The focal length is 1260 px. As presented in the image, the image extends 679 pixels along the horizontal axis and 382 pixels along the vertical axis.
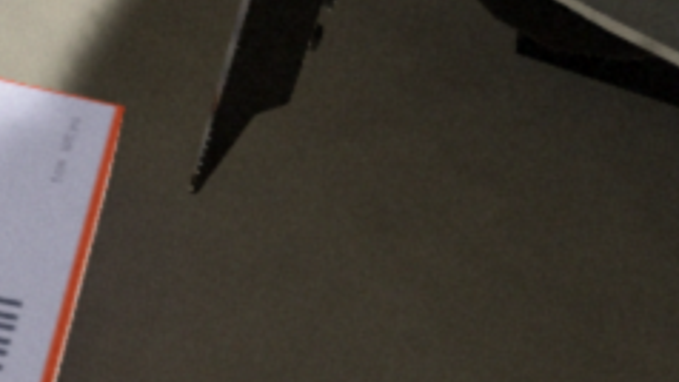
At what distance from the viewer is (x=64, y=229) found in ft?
0.946

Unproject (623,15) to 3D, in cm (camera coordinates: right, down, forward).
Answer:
(7.8, -4.8, 34.3)

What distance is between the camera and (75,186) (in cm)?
30.0

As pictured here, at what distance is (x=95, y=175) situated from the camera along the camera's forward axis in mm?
305

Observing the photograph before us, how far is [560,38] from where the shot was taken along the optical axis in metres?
0.424

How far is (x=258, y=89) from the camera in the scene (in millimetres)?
235

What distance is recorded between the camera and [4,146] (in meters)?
0.304

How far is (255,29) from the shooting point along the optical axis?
0.744 ft

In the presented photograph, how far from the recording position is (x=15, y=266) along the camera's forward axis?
0.904 feet

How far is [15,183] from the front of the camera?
0.295 metres
